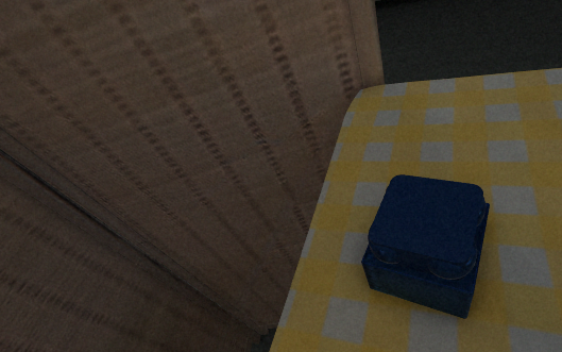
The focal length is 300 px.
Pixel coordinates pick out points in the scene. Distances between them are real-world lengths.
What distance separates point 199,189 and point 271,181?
0.12 meters

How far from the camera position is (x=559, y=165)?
0.21 meters

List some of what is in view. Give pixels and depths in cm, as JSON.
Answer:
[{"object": "dark blue block", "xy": [413, 254], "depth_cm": 14.7}]

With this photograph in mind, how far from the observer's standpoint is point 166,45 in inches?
14.55

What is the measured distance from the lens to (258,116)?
42.3 centimetres

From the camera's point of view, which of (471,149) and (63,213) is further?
(63,213)

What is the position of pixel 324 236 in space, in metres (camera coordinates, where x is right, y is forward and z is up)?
(0.038, 0.245, -0.051)

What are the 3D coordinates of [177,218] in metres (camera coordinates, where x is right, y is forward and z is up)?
(-0.175, 0.560, -0.078)

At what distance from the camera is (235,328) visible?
84.7cm

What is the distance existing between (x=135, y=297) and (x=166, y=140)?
326 millimetres

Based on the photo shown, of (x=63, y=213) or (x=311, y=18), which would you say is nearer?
(x=311, y=18)

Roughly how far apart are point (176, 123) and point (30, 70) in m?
0.15

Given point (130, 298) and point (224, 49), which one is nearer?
point (224, 49)

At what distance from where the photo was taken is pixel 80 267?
0.51 meters

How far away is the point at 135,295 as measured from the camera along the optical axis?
1.933ft

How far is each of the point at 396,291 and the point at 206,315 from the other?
0.69 meters

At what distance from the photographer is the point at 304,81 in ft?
1.28

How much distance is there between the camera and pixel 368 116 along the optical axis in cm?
34.1
